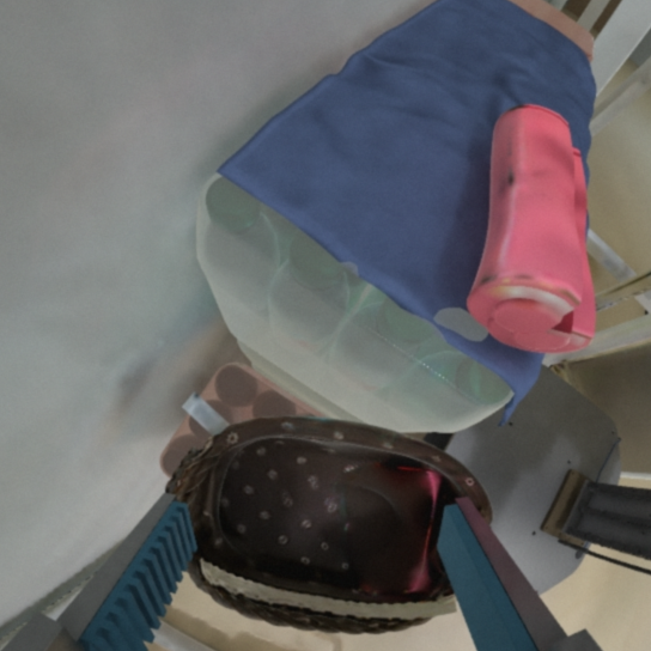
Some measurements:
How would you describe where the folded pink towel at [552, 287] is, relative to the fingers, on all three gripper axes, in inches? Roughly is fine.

4 inches right, 2 inches up and 2 inches forward to get there.

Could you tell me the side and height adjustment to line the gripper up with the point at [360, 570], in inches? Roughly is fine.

2 inches right and 10 inches down should do it.

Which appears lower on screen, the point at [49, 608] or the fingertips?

In the picture, the point at [49, 608] appears lower than the fingertips.

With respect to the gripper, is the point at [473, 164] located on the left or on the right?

Going by the photo, right.

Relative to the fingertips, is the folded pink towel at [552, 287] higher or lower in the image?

The folded pink towel at [552, 287] is higher in the image.

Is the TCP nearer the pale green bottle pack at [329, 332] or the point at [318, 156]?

The pale green bottle pack at [329, 332] is the nearer one.

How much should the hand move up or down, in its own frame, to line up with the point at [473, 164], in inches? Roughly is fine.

The gripper's vertical error to the point at [473, 164], expressed in its own frame, is 6 inches up.

